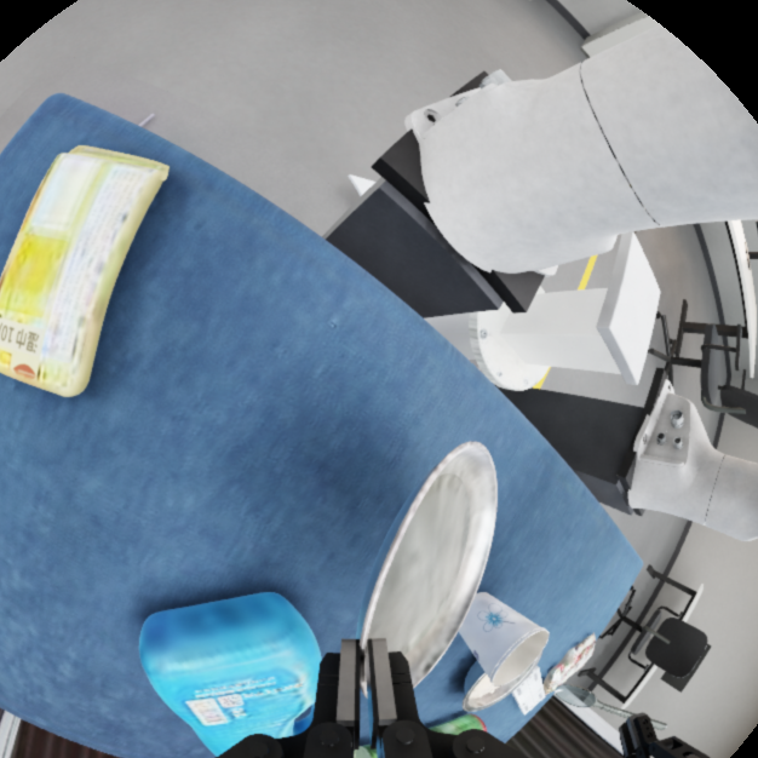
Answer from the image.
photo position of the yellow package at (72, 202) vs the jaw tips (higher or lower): Higher.
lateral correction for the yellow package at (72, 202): 16.4 cm left.
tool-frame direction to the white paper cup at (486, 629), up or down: Down.
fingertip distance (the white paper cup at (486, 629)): 24.0 cm.
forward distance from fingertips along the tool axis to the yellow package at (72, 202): 6.3 cm.
